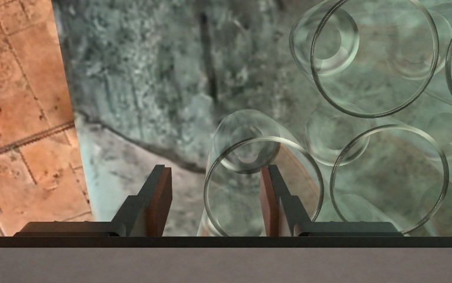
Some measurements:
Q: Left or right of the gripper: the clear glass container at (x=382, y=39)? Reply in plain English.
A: I'm going with right.
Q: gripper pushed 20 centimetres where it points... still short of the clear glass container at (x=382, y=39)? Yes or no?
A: No
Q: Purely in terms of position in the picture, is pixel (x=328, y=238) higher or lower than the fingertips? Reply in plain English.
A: Pixel (x=328, y=238) is lower in the picture.
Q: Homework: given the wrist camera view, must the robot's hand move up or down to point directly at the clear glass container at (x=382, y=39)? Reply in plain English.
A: Should be up.
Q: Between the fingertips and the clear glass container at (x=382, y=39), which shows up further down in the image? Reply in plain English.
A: In the image, the fingertips appear further down.
